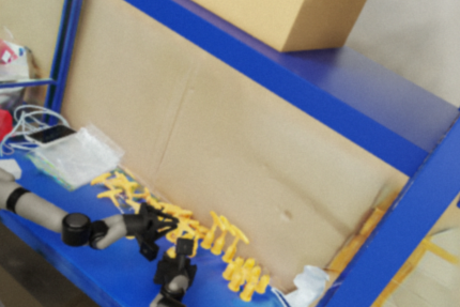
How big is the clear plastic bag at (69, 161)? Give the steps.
True size ≈ 24.9 cm
Opposite edges: (44, 174), (112, 140)
Apparent size = √((112 - 44)² + (174 - 140)²) = 76 px
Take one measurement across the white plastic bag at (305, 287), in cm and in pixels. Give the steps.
True size ≈ 8.6 cm
Opposite edges: (294, 279), (318, 298)
Apparent size = √((318 - 294)² + (298 - 279)²) = 31 px
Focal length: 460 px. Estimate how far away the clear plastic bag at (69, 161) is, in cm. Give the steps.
Depth = focal length · true size / apparent size = 460 · 24.9 / 76 = 150.7 cm
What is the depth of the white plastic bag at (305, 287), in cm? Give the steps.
Depth = focal length · true size / apparent size = 460 · 8.6 / 31 = 127.6 cm
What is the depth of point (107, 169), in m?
1.50
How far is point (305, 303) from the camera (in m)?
1.29
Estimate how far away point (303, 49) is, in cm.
85.3
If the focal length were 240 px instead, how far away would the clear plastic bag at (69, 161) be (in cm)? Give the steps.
Depth = focal length · true size / apparent size = 240 · 24.9 / 76 = 78.6 cm
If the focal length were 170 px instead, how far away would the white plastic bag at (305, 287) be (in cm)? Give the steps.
Depth = focal length · true size / apparent size = 170 · 8.6 / 31 = 47.2 cm
